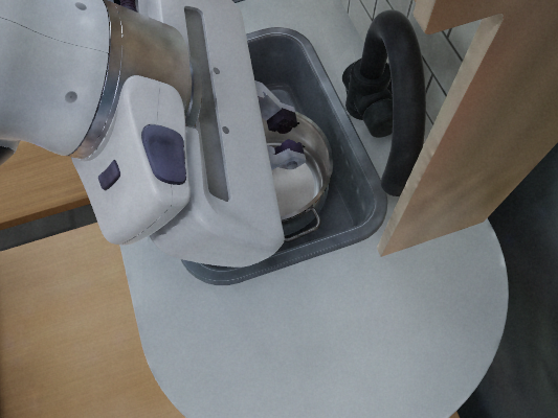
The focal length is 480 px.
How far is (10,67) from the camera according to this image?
0.20 metres

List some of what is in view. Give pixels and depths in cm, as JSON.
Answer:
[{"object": "faucet", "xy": [409, 69], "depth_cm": 29.4}]

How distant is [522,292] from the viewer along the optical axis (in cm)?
52.2

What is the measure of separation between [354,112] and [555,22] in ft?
0.87

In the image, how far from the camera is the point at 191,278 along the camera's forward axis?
1.280 ft

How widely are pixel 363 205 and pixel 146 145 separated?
250 millimetres

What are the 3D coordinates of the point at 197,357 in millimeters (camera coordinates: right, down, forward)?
(-62, 114, 364)

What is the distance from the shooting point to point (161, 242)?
0.28 m

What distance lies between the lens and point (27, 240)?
1.71m

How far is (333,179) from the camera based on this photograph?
19.31 inches

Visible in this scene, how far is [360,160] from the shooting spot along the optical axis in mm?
425

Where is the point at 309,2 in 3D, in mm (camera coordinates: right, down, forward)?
(32, -219, 512)

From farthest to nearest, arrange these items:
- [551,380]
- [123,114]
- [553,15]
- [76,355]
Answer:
[76,355], [551,380], [123,114], [553,15]

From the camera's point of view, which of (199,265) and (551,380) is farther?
(551,380)

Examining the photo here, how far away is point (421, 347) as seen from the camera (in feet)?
1.20

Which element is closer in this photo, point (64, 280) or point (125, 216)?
point (125, 216)

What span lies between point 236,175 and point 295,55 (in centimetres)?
25.3

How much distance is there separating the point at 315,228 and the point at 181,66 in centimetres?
20.4
